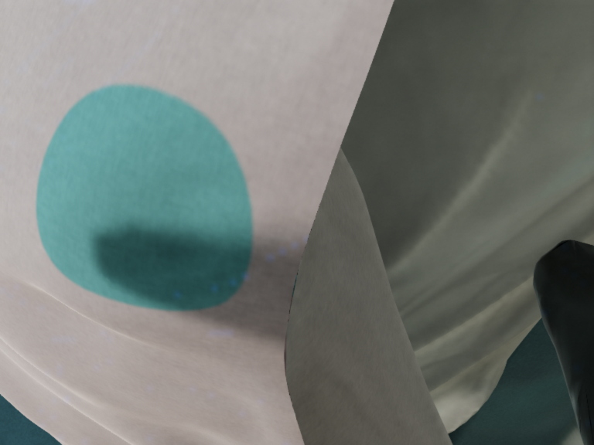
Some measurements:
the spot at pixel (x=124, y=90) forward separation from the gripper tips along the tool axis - 0.010 m
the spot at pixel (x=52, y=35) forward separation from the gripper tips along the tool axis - 0.029 m
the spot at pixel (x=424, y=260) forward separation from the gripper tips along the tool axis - 0.273 m
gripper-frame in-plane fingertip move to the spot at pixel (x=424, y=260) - 0.082 m right and 0.160 m down
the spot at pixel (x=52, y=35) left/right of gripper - Left
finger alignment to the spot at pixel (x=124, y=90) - 0.019 m left and 0.025 m up
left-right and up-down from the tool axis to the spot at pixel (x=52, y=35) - 0.034 m left and 0.028 m up
